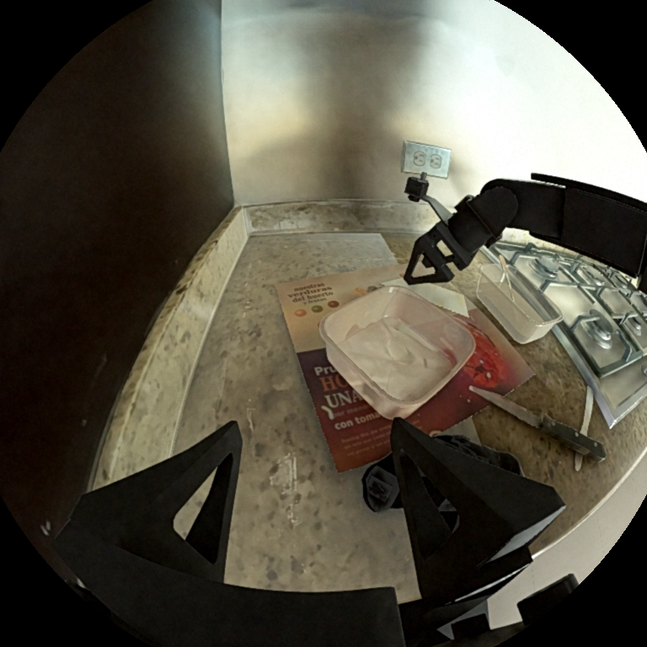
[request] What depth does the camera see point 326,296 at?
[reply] 37.1 cm
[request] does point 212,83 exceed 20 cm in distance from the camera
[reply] Yep
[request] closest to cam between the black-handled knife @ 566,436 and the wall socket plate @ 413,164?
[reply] The black-handled knife
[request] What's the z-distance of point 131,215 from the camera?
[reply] 17.3 cm
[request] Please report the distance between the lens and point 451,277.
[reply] 28.9 cm
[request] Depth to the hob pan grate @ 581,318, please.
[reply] 26.5 cm
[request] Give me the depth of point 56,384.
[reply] 9.2 cm
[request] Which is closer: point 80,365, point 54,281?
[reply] Point 54,281
